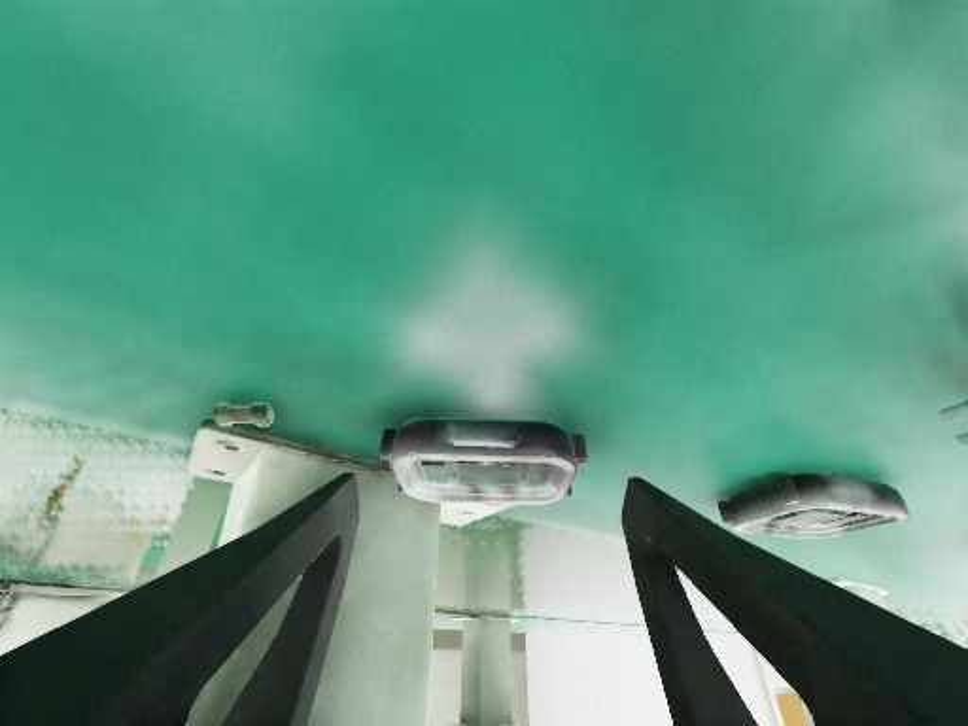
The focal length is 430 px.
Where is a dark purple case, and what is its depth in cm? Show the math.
Pixel: (511, 469)
Edge pixels: (381, 458), (586, 464)
Size in pixels = sqrt((586 - 381)^2 + (464 - 458)^2) = 205 px
Real size ≈ 4.9 cm
Distance from the camera = focal length * real size / size in pixels = 430 * 4.9 / 205 = 10.3 cm
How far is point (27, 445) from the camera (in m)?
0.128
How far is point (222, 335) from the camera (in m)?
0.080
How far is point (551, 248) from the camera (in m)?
0.062
